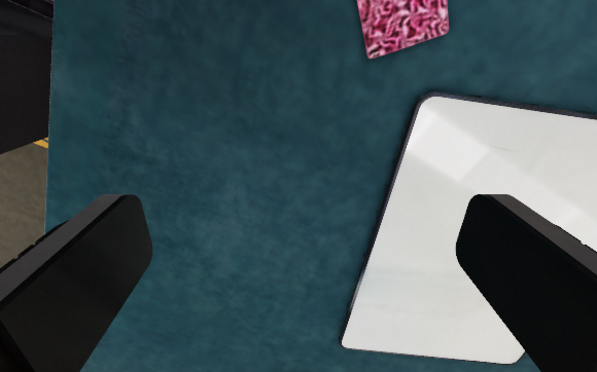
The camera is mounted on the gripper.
1. How far into the scene is the surface at [105, 31], counting from the camera?
194 mm, roughly.
2. Please tell me the depth of the surface at [301, 83] as seen from the camera.
Depth: 211 mm.
3. From where this photo was taken, how far away is the surface at [351, 112]?
Estimated at 222 mm.
4. How far is the surface at [434, 58] from me, looking through this camera?
The surface at [434, 58] sits about 205 mm away.
5. I'd like to know which is nearer the camera: the surface at [166, 9] or the surface at [479, 97].
The surface at [166, 9] is nearer the lens.
6. distance from the surface at [166, 9] to the surface at [105, 31]?
Close to 47 mm.
